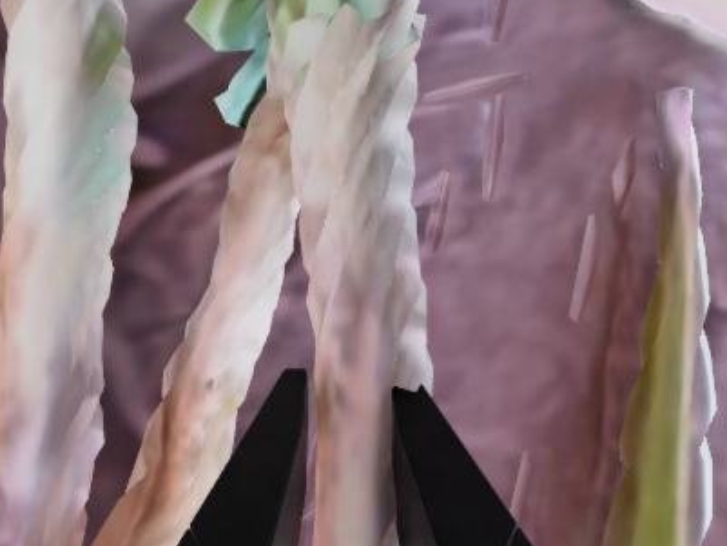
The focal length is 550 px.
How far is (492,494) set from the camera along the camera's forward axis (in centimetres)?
7.3

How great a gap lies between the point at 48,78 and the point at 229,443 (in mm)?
91

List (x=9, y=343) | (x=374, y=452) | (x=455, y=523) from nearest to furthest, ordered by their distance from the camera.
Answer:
1. (x=455, y=523)
2. (x=374, y=452)
3. (x=9, y=343)

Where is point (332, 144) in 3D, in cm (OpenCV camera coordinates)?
(-0.5, -2.2, 9.2)

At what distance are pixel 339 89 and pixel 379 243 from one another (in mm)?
26

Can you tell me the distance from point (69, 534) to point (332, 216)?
3.81 inches

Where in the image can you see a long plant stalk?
[312, 51]

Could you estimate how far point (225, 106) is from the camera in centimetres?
12.6

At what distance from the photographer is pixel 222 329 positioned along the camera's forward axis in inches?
4.80

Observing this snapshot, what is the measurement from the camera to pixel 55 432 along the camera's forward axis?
0.11 metres

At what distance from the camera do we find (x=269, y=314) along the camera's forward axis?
0.415 ft

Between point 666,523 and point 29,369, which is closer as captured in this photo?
point 29,369

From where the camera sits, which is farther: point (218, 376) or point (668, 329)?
point (668, 329)

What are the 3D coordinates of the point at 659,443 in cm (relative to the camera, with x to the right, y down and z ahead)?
(7.2, 4.2, 14.0)

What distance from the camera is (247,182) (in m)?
0.12

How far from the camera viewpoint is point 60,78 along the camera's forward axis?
0.11 m

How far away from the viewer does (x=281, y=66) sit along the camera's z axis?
0.326 feet
